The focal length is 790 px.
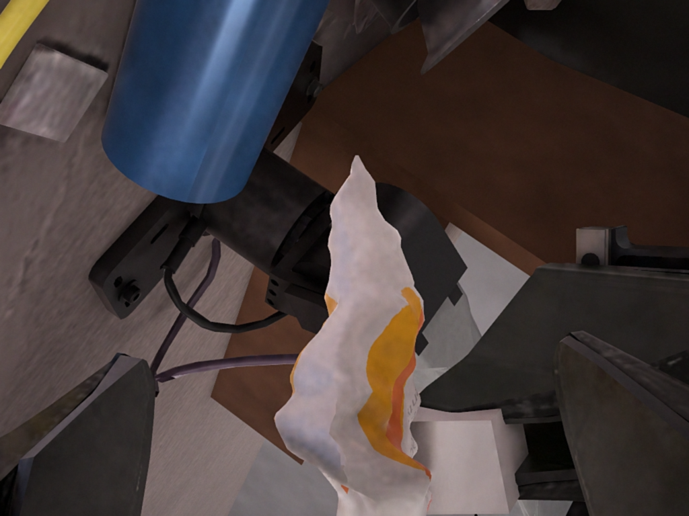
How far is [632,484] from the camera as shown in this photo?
0.377 ft

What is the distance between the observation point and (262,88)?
0.951ft

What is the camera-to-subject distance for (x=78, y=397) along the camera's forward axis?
12.3 centimetres

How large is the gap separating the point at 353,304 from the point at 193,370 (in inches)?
13.22

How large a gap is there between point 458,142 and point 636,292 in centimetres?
38.2

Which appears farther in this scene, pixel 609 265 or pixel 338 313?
pixel 609 265

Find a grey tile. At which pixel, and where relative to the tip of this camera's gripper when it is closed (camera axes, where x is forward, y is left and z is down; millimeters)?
(37, 106), offset (137, 111, -69)

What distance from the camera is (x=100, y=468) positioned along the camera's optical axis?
4.69 inches

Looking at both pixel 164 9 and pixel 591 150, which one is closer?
pixel 164 9

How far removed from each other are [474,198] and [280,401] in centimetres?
37.2

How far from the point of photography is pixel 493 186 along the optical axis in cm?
56.1

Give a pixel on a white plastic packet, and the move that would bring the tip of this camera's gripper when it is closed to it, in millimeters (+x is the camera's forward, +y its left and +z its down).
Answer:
(371,385), offset (-13, -4, 6)

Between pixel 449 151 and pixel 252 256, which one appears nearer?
pixel 252 256

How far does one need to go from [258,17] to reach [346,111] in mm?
301

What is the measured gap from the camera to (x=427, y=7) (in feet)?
1.278

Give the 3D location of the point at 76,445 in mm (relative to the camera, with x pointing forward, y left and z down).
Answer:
(109, 37, 26)

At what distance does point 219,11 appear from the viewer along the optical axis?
10.38 inches

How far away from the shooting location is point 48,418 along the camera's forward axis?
0.372 feet

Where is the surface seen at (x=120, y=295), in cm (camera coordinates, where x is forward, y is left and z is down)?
(44.0, 12.5, 2.1)
